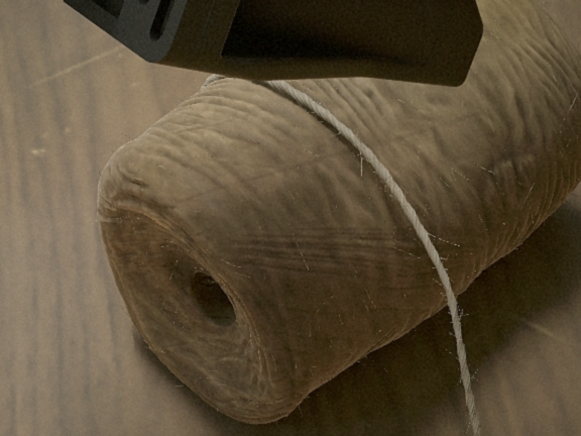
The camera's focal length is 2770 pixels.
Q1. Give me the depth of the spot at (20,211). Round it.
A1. 68 cm

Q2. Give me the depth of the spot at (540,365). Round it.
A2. 63 cm

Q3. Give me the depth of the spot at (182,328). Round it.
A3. 62 cm

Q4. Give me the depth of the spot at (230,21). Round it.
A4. 44 cm

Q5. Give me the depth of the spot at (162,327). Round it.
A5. 62 cm

